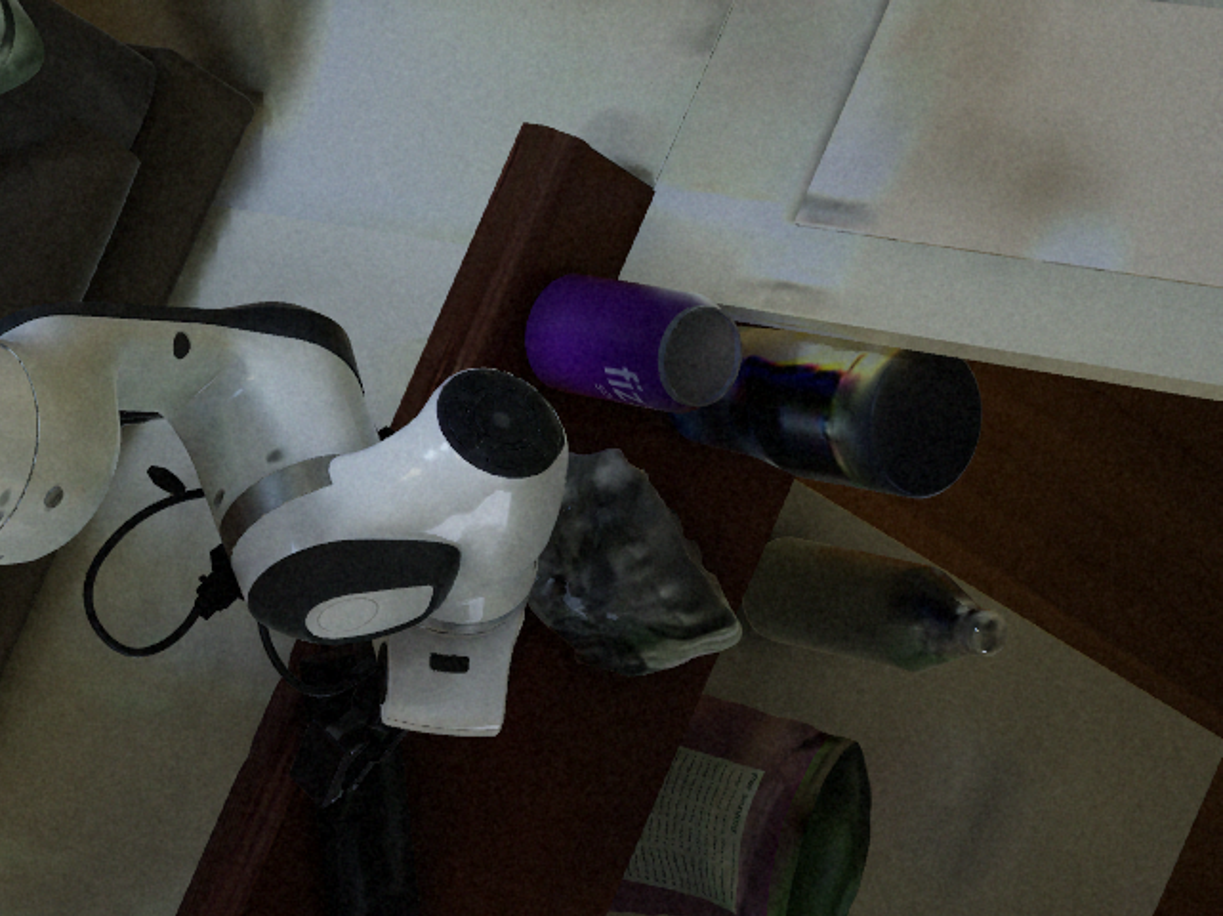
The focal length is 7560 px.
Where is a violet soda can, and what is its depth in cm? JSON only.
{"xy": [647, 348], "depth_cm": 413.8}
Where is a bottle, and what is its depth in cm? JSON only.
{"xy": [865, 613], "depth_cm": 447.2}
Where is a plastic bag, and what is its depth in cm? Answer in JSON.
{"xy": [624, 615], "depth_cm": 421.7}
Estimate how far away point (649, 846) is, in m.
4.448
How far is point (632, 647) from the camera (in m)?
4.246
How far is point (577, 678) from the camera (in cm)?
428.4
